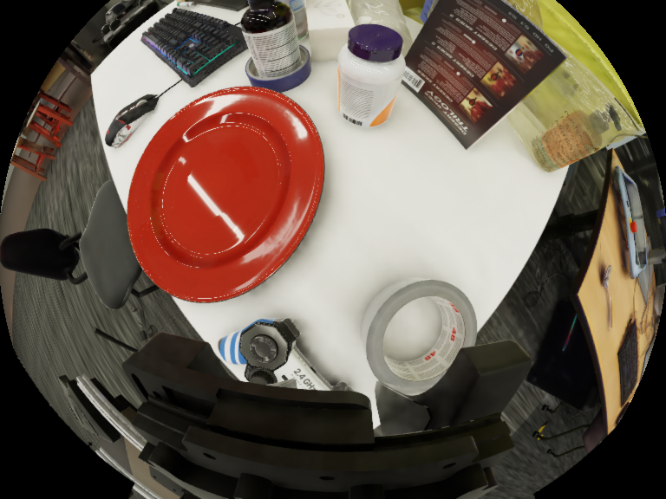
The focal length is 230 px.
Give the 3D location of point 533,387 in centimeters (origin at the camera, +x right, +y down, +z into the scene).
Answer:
(127.1, 87.5, 87.1)

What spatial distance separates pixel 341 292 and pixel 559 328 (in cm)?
150.1

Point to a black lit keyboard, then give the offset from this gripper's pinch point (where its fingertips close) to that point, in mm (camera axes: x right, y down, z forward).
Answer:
(199, 38), offset (-234, -462, 91)

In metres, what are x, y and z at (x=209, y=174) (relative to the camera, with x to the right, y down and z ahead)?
(-0.143, -0.087, 0.231)

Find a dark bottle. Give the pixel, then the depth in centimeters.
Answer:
(282, 48), 18.1 centimeters

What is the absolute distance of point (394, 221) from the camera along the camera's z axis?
227 mm

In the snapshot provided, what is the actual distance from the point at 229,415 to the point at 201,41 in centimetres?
48.8

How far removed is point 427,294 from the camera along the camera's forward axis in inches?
6.84

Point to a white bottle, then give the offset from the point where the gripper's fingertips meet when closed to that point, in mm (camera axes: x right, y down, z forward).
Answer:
(365,107), offset (30, -235, 57)

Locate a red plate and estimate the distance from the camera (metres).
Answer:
[245,184], 0.229 metres

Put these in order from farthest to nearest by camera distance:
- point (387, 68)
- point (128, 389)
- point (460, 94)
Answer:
point (128, 389)
point (460, 94)
point (387, 68)

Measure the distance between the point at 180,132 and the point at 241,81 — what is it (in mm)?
110

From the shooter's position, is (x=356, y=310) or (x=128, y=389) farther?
(x=128, y=389)

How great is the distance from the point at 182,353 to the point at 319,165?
198mm

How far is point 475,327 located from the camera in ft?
0.558

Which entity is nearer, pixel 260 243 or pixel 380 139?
pixel 260 243

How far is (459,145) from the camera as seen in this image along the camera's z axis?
0.234 meters

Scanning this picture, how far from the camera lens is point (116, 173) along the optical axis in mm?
241

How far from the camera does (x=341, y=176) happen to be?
0.232 m

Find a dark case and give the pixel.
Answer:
[492, 66]

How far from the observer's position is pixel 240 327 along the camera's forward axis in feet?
0.723

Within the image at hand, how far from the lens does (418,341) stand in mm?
216

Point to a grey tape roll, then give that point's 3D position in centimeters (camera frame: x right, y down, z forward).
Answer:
(408, 372), at (7.0, 11.5, 18.5)
